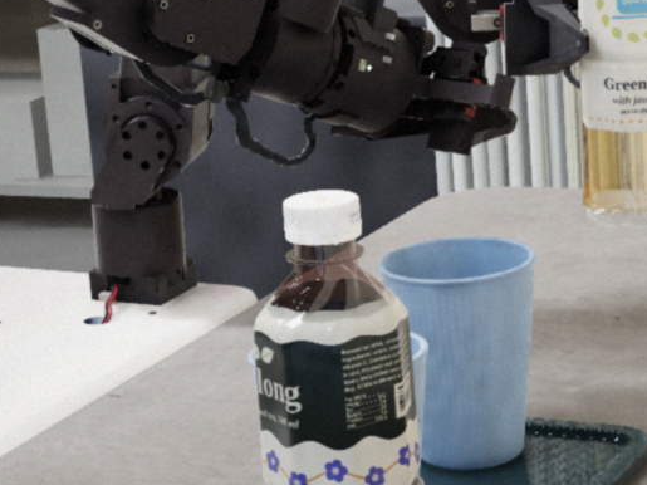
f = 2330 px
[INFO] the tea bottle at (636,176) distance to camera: 1.32 m.
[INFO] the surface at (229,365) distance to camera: 1.44 m.
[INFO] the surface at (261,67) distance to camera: 1.20 m.
